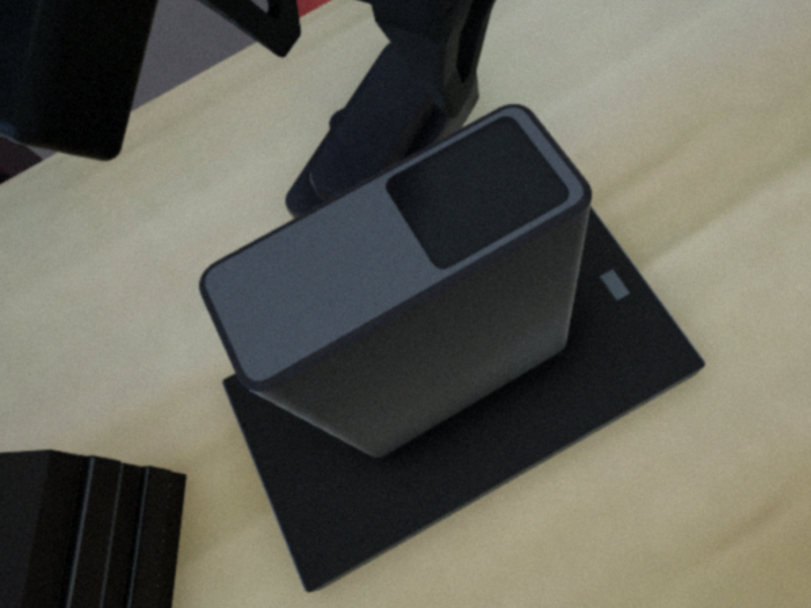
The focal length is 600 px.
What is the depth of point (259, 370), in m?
0.123
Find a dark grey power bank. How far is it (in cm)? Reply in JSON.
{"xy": [452, 327], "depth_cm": 14.6}
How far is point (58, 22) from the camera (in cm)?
10.3
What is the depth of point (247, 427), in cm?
22.8
